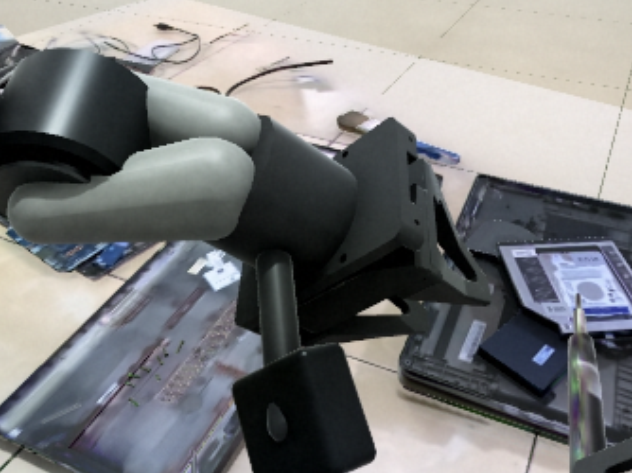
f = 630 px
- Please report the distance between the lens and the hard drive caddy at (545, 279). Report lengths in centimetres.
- 63.0 centimetres.
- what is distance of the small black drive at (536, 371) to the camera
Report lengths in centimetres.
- 55.5 centimetres.
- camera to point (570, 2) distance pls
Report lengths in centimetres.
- 152.4 centimetres.
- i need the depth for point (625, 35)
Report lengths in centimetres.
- 132.8 centimetres.
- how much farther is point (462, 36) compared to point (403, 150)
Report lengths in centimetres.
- 109.2 centimetres.
